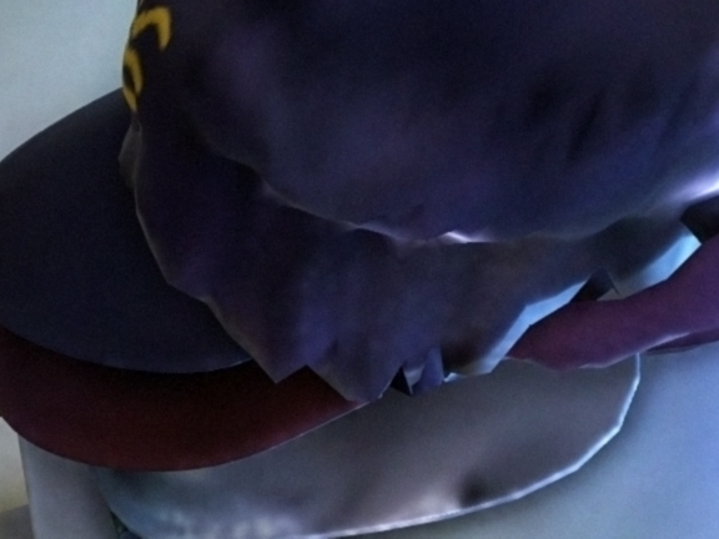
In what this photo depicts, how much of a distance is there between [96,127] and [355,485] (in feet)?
0.470

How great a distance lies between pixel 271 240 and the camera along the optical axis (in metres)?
0.936

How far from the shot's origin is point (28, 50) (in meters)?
1.167

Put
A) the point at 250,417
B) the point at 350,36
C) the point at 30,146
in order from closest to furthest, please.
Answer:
the point at 350,36 → the point at 250,417 → the point at 30,146

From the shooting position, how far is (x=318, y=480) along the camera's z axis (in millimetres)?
989

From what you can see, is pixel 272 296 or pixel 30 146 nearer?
pixel 272 296

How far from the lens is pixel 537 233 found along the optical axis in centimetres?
91.8

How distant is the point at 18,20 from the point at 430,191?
1.117 feet

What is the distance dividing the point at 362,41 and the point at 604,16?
0.065 metres

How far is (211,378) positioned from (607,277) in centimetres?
12.3

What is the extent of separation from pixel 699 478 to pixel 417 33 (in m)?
0.171

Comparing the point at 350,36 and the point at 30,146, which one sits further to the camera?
the point at 30,146

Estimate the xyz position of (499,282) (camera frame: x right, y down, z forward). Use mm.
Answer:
(39, 4, 938)

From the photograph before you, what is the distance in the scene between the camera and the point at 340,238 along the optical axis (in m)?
0.927

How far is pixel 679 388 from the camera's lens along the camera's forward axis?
99.7cm

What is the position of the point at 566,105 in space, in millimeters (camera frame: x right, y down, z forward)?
(54, -43, 872)

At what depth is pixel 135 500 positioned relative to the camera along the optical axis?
0.998m

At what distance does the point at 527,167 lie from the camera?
2.868 ft

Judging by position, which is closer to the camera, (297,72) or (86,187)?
(297,72)

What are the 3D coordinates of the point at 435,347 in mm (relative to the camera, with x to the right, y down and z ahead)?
(21, 22, 948)

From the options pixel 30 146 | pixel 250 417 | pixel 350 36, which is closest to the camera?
pixel 350 36

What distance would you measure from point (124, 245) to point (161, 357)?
41mm

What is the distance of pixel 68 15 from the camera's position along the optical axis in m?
1.175
